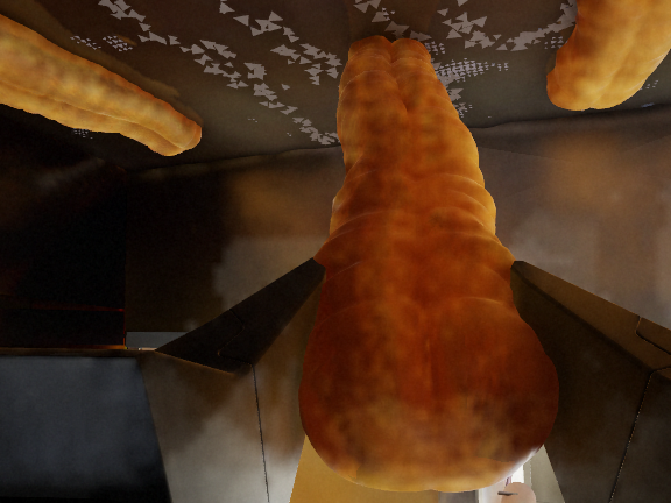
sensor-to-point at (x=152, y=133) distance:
300 millimetres
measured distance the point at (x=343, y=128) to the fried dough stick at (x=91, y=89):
153 millimetres
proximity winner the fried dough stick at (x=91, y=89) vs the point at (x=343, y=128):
The point at (x=343, y=128)
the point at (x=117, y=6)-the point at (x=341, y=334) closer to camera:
The point at (x=341, y=334)
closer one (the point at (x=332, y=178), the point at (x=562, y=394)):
The point at (x=562, y=394)
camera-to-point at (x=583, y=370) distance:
71 millimetres
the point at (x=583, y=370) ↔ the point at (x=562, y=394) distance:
9 millimetres
